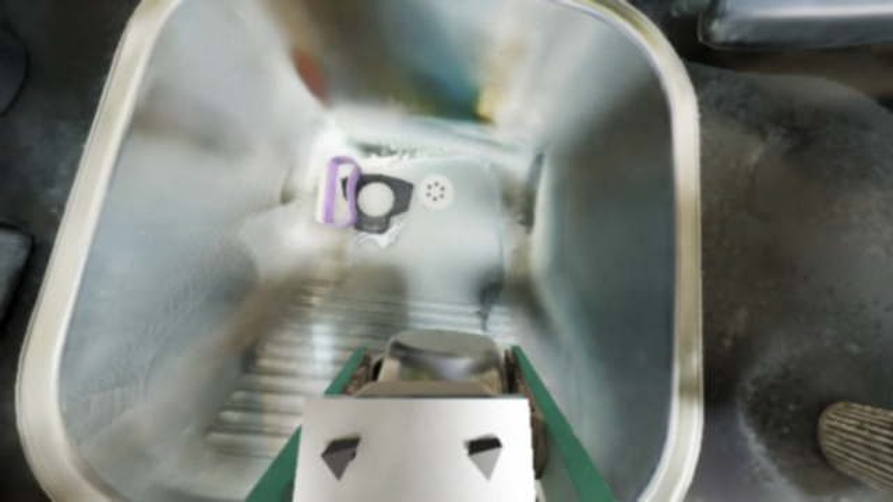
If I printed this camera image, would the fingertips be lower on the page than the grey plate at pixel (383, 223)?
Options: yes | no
yes

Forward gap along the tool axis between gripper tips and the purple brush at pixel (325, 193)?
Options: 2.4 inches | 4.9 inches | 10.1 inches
10.1 inches

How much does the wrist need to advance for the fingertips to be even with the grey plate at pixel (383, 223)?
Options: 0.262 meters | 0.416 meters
0.262 meters

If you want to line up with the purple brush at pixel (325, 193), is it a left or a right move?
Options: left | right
left

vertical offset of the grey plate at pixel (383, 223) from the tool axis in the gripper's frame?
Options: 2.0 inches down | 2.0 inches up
2.0 inches up

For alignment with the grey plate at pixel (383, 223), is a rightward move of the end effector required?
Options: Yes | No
No

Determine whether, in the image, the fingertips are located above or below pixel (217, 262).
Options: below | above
below

